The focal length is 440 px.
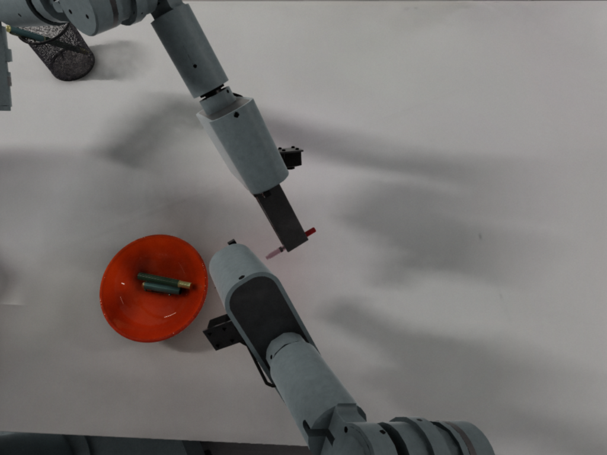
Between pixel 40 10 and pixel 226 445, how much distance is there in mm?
1220

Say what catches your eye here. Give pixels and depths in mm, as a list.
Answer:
- teal pen cap (152, 285): 638 mm
- black mesh pen cup (64, 70): 825 mm
- green pen barrel (185, 285): 629 mm

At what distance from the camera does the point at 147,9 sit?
402 mm

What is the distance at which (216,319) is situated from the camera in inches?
17.30

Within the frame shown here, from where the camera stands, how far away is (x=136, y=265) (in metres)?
0.652

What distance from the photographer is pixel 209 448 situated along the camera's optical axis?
1.300m

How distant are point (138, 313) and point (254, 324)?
1.134 ft

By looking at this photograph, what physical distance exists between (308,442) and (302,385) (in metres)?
0.037

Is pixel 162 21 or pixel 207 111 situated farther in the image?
pixel 207 111

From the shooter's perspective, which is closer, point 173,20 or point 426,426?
point 426,426

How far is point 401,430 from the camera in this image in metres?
0.257

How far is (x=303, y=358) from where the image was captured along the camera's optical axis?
1.064 ft

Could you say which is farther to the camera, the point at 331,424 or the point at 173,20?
the point at 173,20

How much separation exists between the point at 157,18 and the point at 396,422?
0.400m

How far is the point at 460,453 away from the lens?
0.856 feet

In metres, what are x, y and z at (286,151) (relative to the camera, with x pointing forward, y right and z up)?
(0.495, -0.020, 0.086)

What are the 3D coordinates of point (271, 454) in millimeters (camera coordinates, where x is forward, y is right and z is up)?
(1288, -94, -669)

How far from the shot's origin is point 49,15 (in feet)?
1.472
